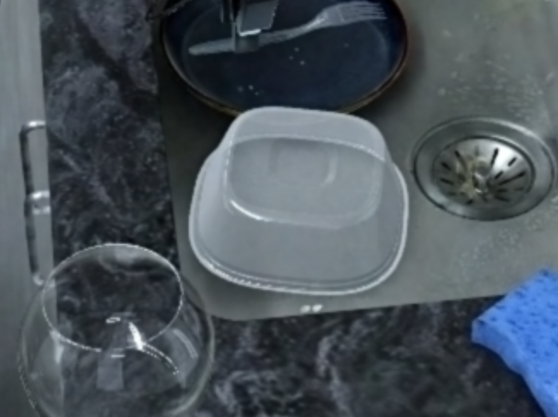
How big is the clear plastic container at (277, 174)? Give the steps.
Physical span ~ 17.5 cm
Opposite edges: (194, 190), (408, 211)
Span in pixels = sqrt((408 - 194)**2 + (211 - 190)**2) = 215 px
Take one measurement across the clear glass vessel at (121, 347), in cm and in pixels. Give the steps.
Physical span ~ 12.1 cm
Opposite edges: (17, 347), (214, 347)
Span in pixels = 214 - 17 = 197 px
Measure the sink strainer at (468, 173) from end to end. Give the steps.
Physical span ~ 8.4 cm
Opposite edges: (433, 173), (532, 173)
Span in pixels = 532 - 433 = 99 px
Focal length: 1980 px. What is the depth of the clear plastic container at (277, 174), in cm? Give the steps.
Distance from the camera = focal length * physical span / span in pixels = 1980 * 17.5 / 215 = 161.2 cm
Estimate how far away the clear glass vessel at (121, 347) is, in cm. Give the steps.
Distance from the camera = focal length * physical span / span in pixels = 1980 * 12.1 / 197 = 121.6 cm
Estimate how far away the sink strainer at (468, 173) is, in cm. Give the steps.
Distance from the camera = focal length * physical span / span in pixels = 1980 * 8.4 / 99 = 168.0 cm
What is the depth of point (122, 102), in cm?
149.1
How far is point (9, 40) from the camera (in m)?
2.835
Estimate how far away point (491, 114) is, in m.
1.710
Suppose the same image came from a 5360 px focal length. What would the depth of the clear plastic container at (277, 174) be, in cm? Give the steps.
Distance from the camera = focal length * physical span / span in pixels = 5360 * 17.5 / 215 = 436.3 cm
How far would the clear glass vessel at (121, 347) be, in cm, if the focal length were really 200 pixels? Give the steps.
Distance from the camera = focal length * physical span / span in pixels = 200 * 12.1 / 197 = 12.3 cm
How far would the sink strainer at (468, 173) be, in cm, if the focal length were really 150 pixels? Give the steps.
Distance from the camera = focal length * physical span / span in pixels = 150 * 8.4 / 99 = 12.7 cm
